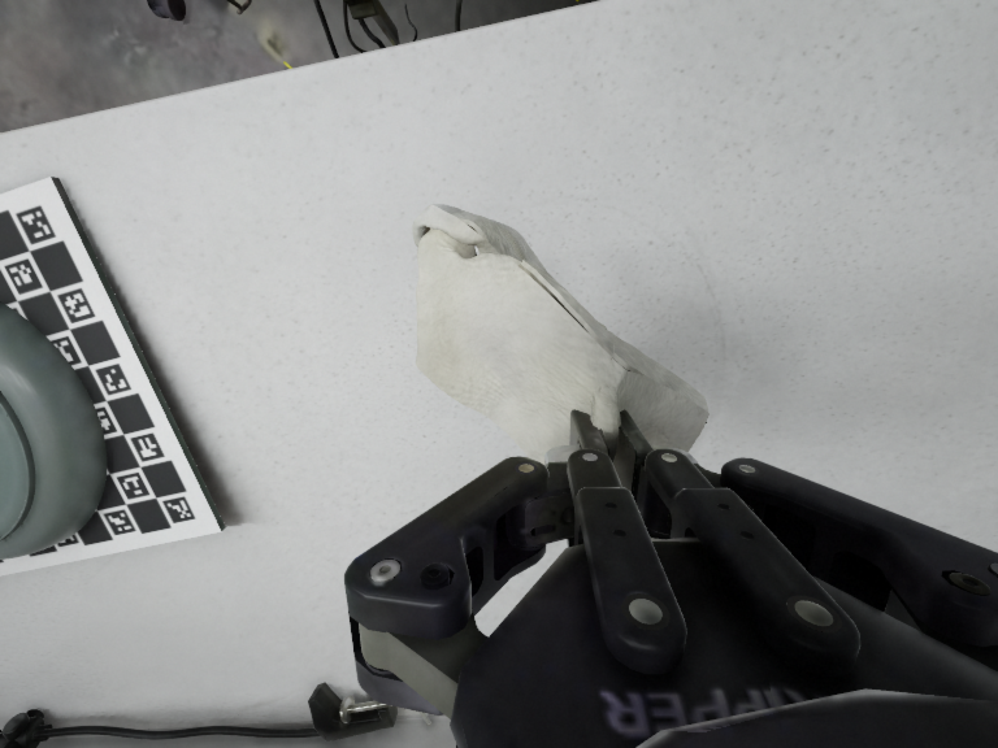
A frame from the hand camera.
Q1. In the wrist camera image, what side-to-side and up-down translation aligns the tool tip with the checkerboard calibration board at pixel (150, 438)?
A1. 13 inches left and 4 inches down to line up with the checkerboard calibration board.

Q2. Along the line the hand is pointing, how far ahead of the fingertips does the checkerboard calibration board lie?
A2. Looks like 7 inches.

